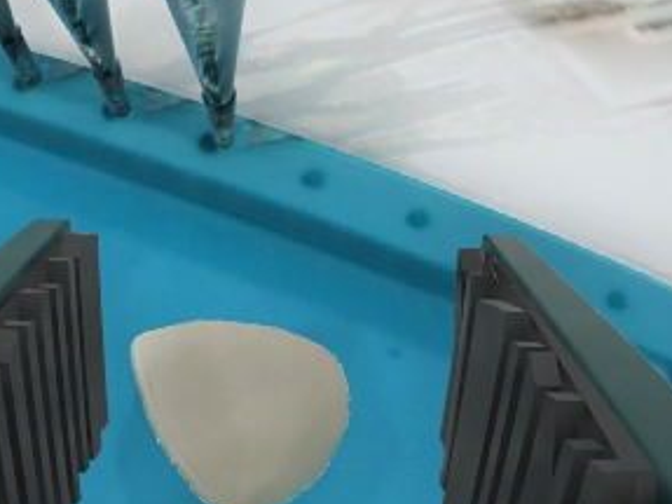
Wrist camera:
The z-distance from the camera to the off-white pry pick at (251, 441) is 9.7 cm.
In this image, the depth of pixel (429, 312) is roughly 10.6 cm.
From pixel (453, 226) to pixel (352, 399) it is 2.7 cm.
